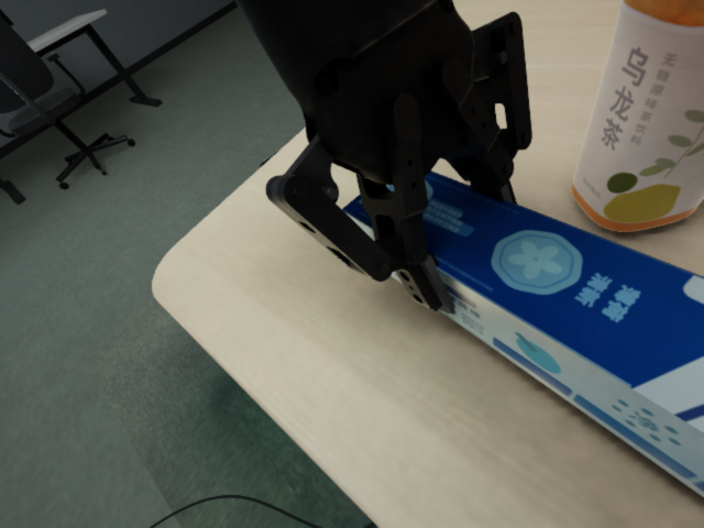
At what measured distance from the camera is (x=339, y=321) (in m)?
0.238

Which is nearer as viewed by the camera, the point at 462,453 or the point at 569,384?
the point at 569,384

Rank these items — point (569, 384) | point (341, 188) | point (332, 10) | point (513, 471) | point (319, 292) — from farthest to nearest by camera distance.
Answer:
point (341, 188), point (319, 292), point (513, 471), point (569, 384), point (332, 10)

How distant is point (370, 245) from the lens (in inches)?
5.28

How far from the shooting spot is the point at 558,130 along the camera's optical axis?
29.0 centimetres

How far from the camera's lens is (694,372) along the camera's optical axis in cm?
10.4

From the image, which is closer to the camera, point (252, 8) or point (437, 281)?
point (252, 8)

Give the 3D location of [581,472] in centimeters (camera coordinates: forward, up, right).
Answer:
(15.2, -9.6, 10.6)

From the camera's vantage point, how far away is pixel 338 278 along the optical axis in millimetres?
262

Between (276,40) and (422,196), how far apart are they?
0.076m

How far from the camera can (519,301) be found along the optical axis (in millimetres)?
134

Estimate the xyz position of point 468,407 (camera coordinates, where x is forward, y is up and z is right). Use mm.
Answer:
(181, -79, 64)

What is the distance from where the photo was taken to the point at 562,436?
161 mm

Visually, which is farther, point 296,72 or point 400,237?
point 400,237

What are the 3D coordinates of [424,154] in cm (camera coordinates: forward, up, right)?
(13.8, 4.6, 3.0)

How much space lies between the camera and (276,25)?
0.339 ft

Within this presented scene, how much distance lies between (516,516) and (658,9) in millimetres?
224

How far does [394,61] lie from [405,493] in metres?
0.196

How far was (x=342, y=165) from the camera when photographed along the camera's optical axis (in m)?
0.139

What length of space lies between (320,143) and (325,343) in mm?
147

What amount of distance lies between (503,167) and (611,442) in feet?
0.458

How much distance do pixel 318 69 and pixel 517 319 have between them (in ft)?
0.384

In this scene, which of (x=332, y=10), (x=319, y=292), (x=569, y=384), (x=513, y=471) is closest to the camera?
(x=332, y=10)
